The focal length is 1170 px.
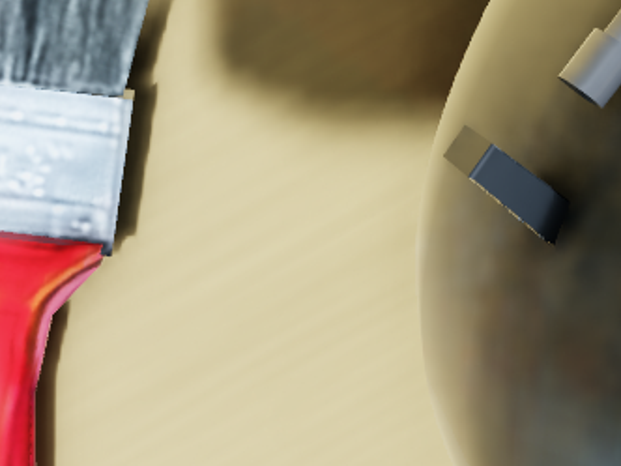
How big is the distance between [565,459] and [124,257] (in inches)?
4.75

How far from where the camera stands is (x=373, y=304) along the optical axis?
0.243 m

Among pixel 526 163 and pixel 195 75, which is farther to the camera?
pixel 195 75

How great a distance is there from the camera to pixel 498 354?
0.145 metres

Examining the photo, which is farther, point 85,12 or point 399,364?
point 399,364

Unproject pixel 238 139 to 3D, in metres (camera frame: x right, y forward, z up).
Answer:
(-0.014, 0.230, 0.018)

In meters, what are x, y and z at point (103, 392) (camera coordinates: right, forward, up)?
(-0.042, 0.240, -0.033)

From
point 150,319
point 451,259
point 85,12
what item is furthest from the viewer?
point 150,319

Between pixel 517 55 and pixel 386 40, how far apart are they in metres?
0.068

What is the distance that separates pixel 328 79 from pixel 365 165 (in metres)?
0.019

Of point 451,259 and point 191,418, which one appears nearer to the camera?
point 451,259

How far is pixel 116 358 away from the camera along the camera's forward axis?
239 mm

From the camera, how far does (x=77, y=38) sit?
0.679 ft

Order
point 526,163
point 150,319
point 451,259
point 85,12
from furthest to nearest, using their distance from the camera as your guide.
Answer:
point 150,319, point 85,12, point 451,259, point 526,163

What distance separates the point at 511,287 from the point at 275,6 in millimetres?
99

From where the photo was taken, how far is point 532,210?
135 millimetres

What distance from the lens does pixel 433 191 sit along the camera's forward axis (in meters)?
0.187

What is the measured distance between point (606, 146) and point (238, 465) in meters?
0.140

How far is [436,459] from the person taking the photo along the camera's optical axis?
25.5 cm

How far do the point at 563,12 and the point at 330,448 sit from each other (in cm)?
12.7

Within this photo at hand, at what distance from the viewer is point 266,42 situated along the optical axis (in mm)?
225

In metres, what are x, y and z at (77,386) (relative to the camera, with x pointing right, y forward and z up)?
(-0.047, 0.239, -0.031)

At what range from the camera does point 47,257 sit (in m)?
0.215
